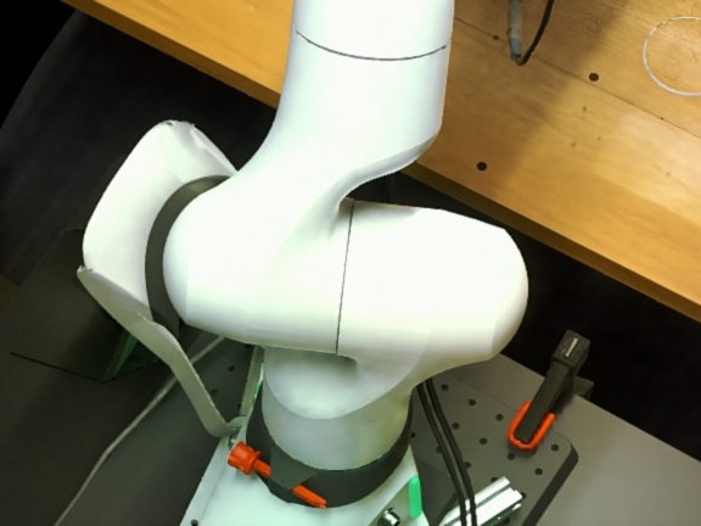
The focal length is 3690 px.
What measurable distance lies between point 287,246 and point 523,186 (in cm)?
58.0

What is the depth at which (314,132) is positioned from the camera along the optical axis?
2.50 metres

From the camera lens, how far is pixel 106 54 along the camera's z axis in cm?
414.2

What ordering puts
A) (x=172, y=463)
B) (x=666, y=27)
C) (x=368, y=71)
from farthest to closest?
(x=666, y=27), (x=172, y=463), (x=368, y=71)

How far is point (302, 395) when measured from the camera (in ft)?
8.77

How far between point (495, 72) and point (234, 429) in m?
0.44

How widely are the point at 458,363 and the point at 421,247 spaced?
3.72 inches

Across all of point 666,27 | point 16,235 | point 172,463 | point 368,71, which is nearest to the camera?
point 368,71

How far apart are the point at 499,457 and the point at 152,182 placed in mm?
373

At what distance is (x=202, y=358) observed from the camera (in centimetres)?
299.6

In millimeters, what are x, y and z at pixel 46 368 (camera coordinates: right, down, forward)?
(-247, 86, 3002)

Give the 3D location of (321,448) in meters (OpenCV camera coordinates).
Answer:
(-0.021, 0.137, 2.714)

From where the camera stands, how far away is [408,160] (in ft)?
8.25

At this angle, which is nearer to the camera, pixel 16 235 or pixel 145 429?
pixel 145 429

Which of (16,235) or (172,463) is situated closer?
(172,463)

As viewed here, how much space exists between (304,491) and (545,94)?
1.745 feet

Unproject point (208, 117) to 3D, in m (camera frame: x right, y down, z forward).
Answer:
(-0.158, -0.162, 4.107)

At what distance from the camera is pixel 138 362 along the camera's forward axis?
3002 millimetres

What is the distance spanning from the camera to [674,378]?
3968 millimetres

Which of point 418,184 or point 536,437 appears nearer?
point 536,437

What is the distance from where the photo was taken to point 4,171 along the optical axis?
406.4 cm

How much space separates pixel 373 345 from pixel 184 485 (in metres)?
0.42

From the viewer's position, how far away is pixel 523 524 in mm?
2936
